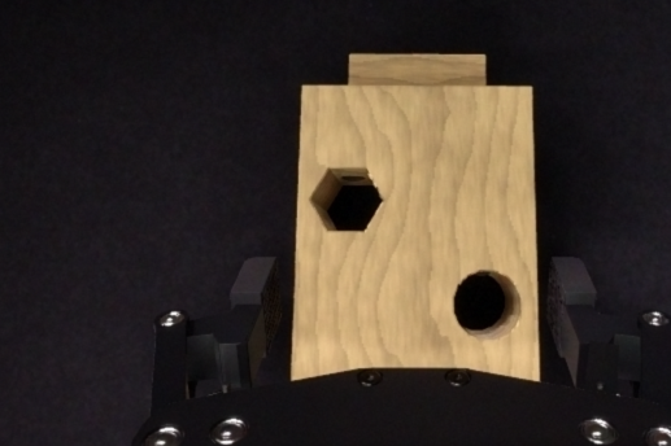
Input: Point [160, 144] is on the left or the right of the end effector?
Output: left
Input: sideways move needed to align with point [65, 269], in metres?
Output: 0.100m to the left
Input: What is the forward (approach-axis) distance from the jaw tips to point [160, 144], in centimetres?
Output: approx. 3.3cm
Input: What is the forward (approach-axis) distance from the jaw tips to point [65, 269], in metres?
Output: approx. 0.015m
